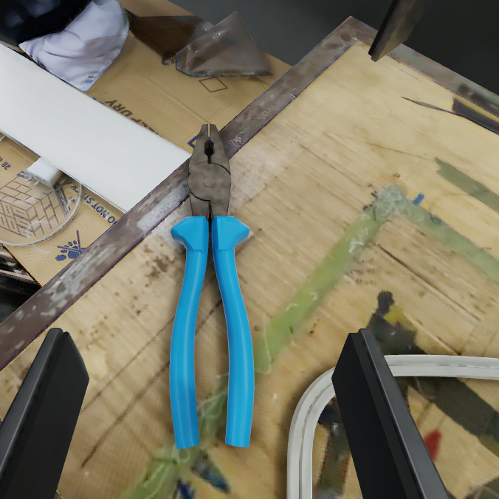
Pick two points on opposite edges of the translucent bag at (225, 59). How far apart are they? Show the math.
Actual size ≈ 11.6 cm
Endpoints: (196, 77), (254, 43)
Size in the image = √((254 - 196)² + (77 - 43)²) = 67 px
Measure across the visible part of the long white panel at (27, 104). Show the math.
Actual size ≈ 13.2 cm
Endpoints: (8, 138), (47, 70)
Size in the image = √((47 - 8)² + (138 - 70)²) = 78 px
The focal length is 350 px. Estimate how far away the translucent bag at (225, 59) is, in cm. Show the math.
Depth = focal length · actual size / size in the image = 350 · 11.6 / 67 = 60.6 cm
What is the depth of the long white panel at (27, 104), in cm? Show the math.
Depth = focal length · actual size / size in the image = 350 · 13.2 / 78 = 59.2 cm
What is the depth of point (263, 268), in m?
0.233
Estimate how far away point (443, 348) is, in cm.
21.4
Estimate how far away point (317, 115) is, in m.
0.285
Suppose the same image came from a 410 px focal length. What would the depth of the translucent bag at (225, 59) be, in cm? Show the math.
Depth = focal length · actual size / size in the image = 410 · 11.6 / 67 = 71.0 cm
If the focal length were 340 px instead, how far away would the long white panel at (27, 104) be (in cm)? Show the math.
Depth = focal length · actual size / size in the image = 340 · 13.2 / 78 = 57.5 cm
